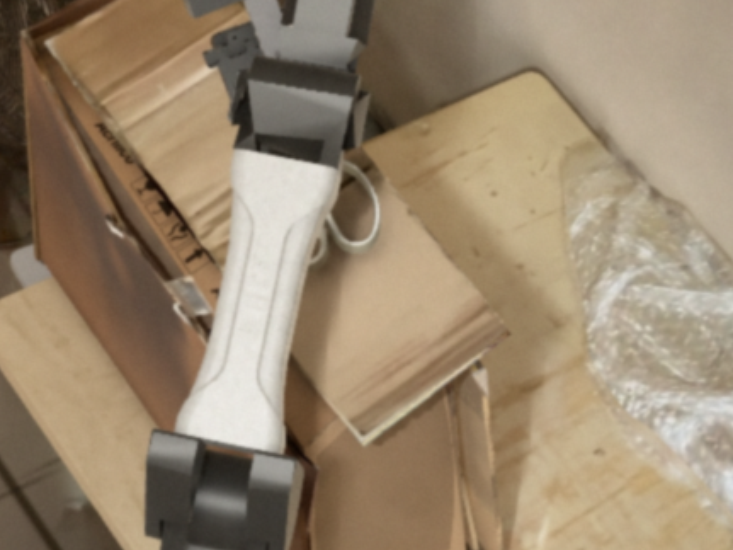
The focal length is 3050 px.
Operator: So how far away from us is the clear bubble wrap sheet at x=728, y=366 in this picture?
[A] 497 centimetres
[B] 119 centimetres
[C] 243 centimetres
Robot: [C]
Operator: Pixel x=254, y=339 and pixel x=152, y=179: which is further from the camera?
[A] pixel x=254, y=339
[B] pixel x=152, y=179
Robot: [B]
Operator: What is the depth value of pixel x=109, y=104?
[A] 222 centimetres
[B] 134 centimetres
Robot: [A]
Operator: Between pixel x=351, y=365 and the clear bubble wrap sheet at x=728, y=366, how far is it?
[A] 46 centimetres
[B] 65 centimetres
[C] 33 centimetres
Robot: [A]
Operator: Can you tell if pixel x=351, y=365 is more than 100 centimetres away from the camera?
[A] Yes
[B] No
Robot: [A]
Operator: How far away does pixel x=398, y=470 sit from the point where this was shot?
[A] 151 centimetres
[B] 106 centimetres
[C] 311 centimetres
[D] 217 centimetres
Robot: [D]
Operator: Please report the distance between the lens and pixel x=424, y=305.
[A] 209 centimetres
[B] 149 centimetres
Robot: [A]
